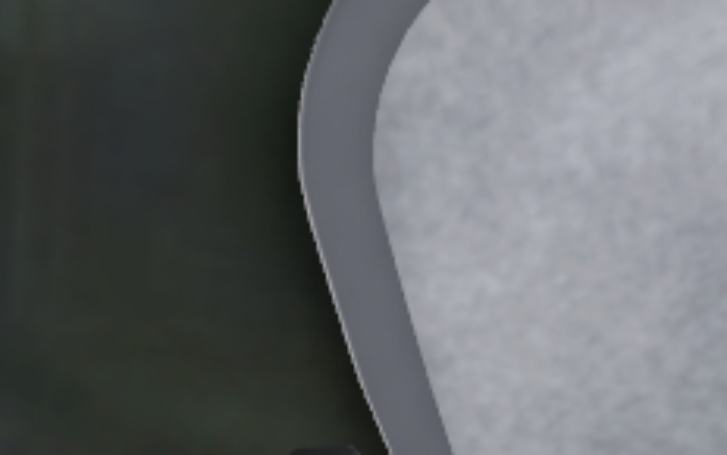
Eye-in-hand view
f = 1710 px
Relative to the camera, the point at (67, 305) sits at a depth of 192 millimeters.
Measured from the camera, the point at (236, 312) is 191 millimeters away.
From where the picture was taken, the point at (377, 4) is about 166 millimeters away.
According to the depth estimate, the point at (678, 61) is 168 millimeters from the camera.
